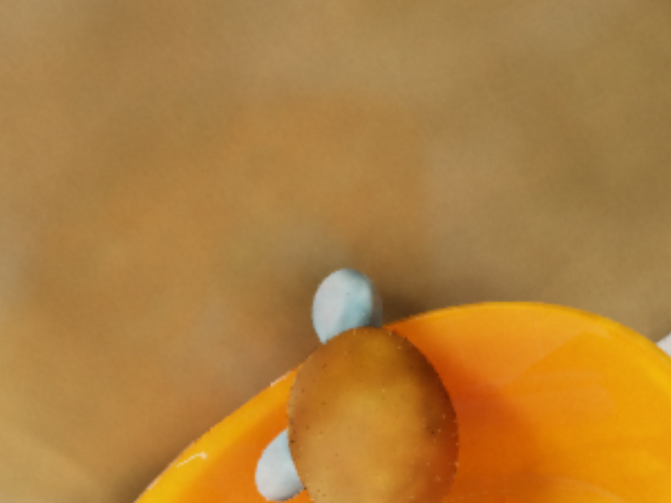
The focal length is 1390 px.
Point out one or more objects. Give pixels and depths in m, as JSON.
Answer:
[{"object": "plush toy", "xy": [379, 448], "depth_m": 0.278}]

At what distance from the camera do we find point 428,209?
32.6 centimetres

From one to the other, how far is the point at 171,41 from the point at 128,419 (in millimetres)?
91

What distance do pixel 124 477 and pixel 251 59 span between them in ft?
0.346

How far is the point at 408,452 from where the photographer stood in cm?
27.8

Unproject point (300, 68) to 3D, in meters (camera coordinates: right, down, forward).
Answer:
(-0.007, -0.039, 0.302)

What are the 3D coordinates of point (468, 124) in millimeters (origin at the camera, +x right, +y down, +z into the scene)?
(30, -29, 320)

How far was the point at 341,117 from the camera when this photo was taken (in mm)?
310

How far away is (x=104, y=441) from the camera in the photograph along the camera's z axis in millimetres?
325

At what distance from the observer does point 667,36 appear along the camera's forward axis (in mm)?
326

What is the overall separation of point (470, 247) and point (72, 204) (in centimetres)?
9.5

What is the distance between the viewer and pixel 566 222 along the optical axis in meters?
0.339

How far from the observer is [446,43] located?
310 millimetres

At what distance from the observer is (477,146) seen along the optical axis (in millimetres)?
323
